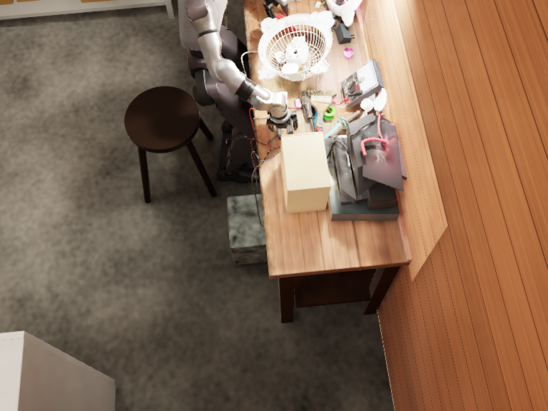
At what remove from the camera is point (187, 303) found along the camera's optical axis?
2.426m

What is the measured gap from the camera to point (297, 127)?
195.6 cm

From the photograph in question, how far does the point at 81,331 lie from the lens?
93.98 inches

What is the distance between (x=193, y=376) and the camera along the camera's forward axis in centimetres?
230.0

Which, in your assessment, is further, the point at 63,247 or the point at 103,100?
the point at 103,100

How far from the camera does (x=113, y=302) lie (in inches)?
95.91

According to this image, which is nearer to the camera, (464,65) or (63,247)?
(464,65)

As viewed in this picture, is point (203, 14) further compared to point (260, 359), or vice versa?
point (260, 359)

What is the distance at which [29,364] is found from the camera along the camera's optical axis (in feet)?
4.896

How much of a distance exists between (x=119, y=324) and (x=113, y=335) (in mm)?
48

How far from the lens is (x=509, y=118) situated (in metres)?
0.980

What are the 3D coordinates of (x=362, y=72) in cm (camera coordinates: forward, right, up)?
(192.5, 29.5, 44.2)

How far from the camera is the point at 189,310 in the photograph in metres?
2.414

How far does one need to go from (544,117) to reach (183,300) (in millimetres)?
1834

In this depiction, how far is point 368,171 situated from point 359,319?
89.9 centimetres

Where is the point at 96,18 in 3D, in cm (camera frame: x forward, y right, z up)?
(309.6, -94.8, 99.7)

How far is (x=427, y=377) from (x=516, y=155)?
0.927 m

